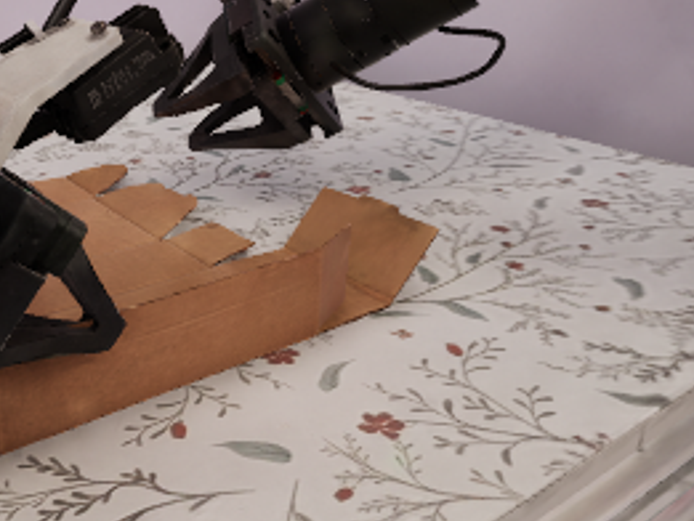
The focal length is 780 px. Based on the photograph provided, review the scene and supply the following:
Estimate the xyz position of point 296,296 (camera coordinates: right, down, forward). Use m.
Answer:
(-0.028, 0.017, 0.392)

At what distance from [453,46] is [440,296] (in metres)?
0.54

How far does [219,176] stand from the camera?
61.8 cm

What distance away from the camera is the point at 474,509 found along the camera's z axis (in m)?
0.32

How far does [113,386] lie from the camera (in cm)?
32.5

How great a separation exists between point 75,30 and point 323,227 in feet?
0.85

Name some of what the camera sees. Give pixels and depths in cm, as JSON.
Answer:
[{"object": "brown cardboard box", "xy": [368, 248], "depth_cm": 47.7}]

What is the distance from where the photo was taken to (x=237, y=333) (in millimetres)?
370

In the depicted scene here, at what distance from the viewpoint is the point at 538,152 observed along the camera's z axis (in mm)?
748

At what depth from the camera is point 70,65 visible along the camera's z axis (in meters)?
0.24

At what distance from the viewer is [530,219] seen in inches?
23.62

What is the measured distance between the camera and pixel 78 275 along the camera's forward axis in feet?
0.91

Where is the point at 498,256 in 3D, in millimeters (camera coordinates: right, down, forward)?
(83, -4, 536)
